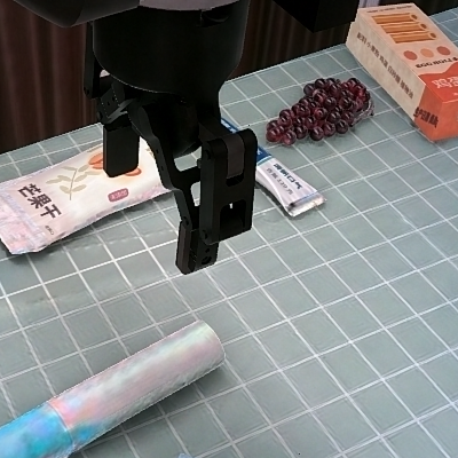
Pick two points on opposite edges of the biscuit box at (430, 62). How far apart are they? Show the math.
True size ≈ 10.1 cm
Endpoints: (394, 99), (451, 42)
Size in the image = √((451 - 394)² + (99 - 42)²) = 81 px
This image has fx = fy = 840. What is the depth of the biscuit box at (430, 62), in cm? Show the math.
Distance from the camera = focal length · true size / size in the image = 840 · 10.1 / 81 = 104.7 cm
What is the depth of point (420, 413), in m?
0.717
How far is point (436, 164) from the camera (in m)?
0.961
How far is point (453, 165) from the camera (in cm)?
96.0
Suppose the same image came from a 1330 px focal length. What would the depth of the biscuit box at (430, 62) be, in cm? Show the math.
Distance from the camera = focal length · true size / size in the image = 1330 · 10.1 / 81 = 165.8 cm
